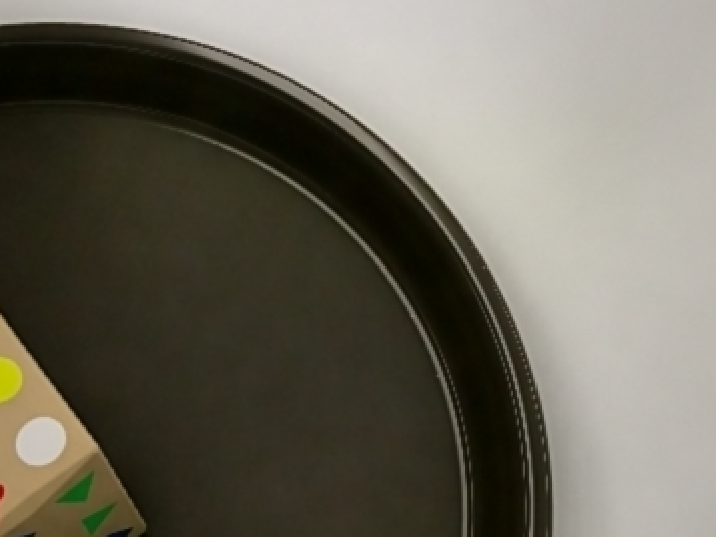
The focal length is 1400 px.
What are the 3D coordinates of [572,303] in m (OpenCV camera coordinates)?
(0.058, 0.010, 0.379)

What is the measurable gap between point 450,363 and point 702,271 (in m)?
0.075

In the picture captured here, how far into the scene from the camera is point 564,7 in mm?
420

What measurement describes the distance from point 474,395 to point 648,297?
0.190 ft

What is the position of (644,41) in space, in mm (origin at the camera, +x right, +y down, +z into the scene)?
(84, -66, 414)

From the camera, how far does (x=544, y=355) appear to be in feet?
1.223

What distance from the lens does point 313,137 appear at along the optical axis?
1.263 feet

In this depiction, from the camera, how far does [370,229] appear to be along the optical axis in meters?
0.384

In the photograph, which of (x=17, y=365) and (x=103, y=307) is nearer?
(x=17, y=365)

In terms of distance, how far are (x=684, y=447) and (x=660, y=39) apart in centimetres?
12.5

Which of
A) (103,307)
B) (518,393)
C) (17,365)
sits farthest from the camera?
(103,307)

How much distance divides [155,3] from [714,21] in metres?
0.166

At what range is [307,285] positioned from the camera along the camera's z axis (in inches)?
14.92

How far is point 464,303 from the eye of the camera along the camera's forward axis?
36.3 cm

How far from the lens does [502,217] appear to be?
0.390 m

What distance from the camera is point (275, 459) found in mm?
358

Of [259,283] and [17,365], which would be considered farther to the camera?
[259,283]

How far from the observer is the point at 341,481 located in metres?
0.355

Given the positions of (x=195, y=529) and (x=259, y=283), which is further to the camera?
(x=259, y=283)

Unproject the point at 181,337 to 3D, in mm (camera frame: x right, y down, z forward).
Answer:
(-47, 19, 373)

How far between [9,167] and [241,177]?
0.218 feet

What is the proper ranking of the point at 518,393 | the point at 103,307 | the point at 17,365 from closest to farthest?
the point at 17,365
the point at 518,393
the point at 103,307

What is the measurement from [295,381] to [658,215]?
111 mm
